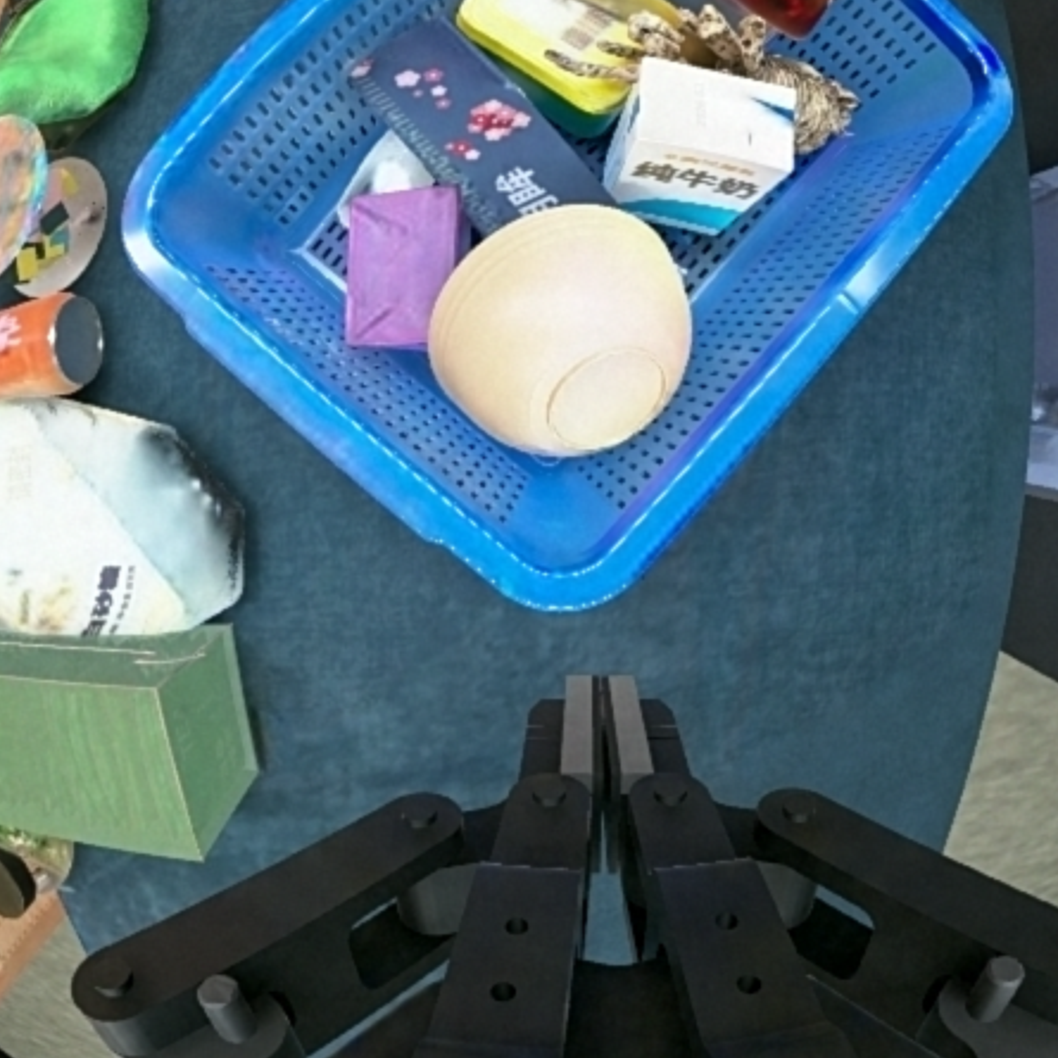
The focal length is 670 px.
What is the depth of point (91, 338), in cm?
29.4
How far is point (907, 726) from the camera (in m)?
0.399
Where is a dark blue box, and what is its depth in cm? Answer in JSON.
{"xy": [424, 60], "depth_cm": 24.5}
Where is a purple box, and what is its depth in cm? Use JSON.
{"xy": [381, 274], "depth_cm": 25.6}
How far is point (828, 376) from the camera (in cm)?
35.0
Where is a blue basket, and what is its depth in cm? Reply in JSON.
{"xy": [191, 257], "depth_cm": 22.3}
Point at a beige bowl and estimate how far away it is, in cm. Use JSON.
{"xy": [526, 319], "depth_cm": 22.9}
